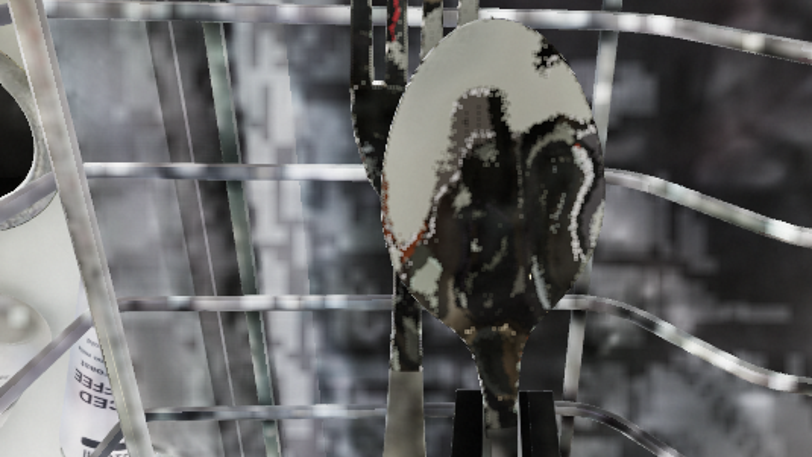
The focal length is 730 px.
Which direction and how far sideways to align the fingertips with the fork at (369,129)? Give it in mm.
It comes to 24 millimeters to the left.
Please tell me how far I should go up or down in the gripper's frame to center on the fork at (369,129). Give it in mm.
Move the gripper 59 millimeters up.
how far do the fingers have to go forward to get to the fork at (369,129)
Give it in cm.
I'd say 1.5 centimeters.
